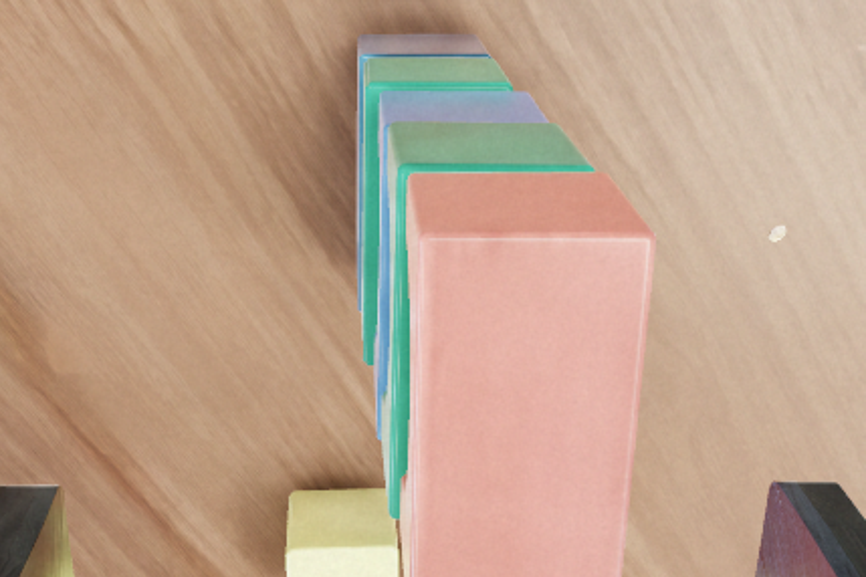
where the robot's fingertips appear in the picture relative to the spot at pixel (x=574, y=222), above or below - below
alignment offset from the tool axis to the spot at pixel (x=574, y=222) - 0.8in right and 1.4in up
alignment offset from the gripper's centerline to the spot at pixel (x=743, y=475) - 4.0in right and 3.3in down
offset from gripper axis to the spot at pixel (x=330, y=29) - 0.5in left and 1.5in up
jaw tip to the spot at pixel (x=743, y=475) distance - 7.8in
